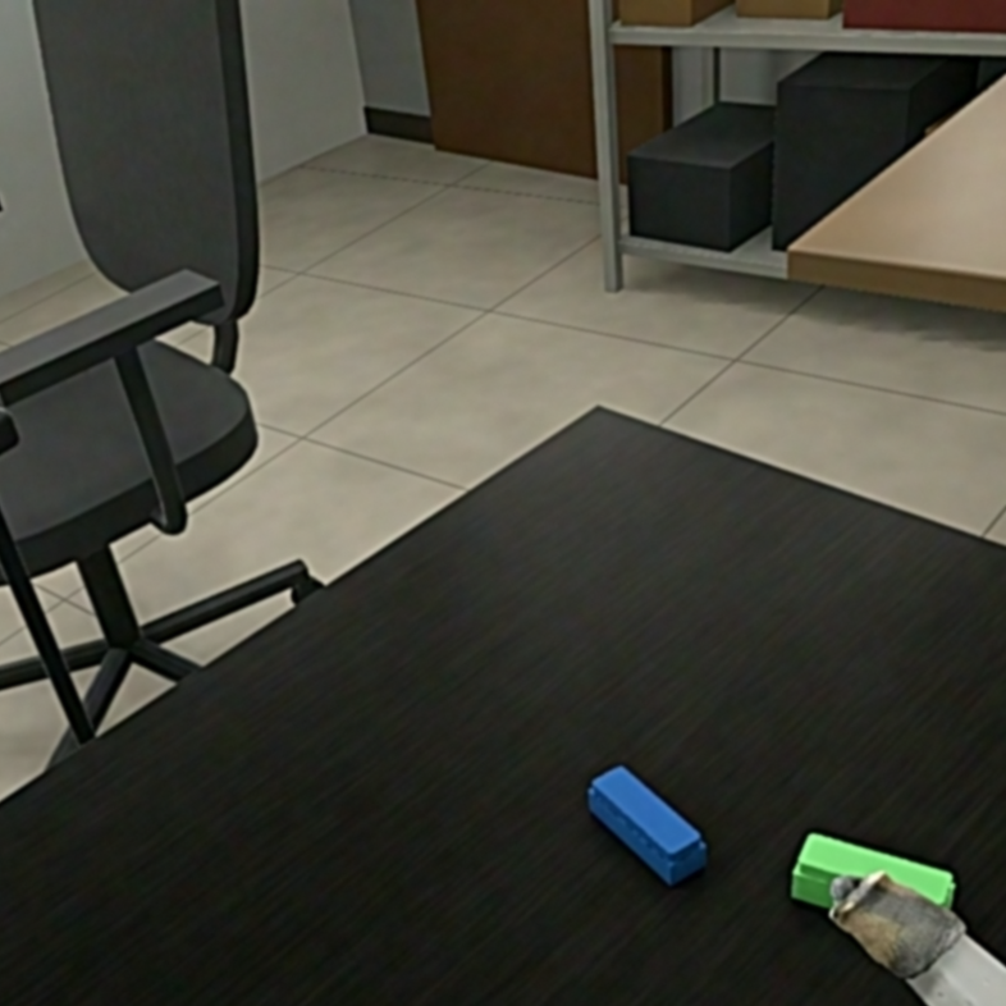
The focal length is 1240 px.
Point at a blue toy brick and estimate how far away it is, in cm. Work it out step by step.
Position in the image: (636, 819)
Endpoints: (598, 778), (696, 870)
Apparent size = √((696 − 598)² + (870 − 778)²) = 134 px
Real size ≈ 5.8 cm
Depth = focal length × real size / apparent size = 1240 × 5.8 / 134 = 53.7 cm
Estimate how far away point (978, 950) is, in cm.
30.5
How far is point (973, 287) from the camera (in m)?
0.943
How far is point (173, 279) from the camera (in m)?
1.318
